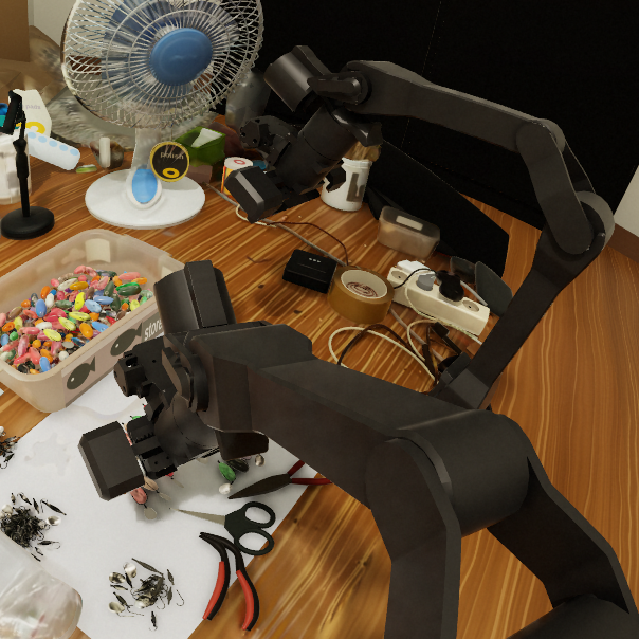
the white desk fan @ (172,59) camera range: 78.2 centimeters.
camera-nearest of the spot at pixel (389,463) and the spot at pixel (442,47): The spot at pixel (389,463).
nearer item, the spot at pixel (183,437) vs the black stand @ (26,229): The spot at pixel (183,437).
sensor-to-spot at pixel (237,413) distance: 28.0 centimeters.
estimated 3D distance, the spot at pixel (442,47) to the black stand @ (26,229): 111.7 centimeters.
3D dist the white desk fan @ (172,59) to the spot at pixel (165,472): 66.6 centimeters.
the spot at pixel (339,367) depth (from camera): 25.7 centimeters.
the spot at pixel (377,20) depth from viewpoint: 130.5 centimeters.
